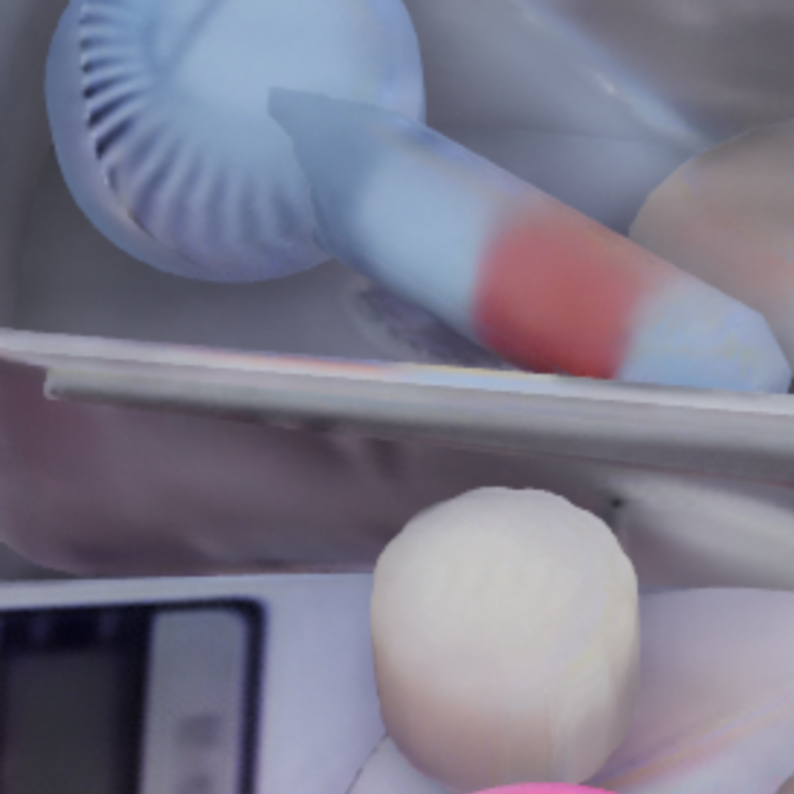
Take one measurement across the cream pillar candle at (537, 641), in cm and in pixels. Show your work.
Physical span ≈ 4.1 cm
Edges: (370, 641), (640, 641)
Span in the image = 640 − 370 = 270 px
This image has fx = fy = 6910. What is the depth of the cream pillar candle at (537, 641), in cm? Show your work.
Distance = focal length × physical span / span in the image = 6910 × 4.1 / 270 = 104.9 cm
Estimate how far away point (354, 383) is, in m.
1.07
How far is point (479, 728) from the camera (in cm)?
104.9
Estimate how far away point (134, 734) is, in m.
1.09
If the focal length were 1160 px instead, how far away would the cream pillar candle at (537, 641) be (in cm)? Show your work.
Distance = focal length × physical span / span in the image = 1160 × 4.1 / 270 = 17.6 cm
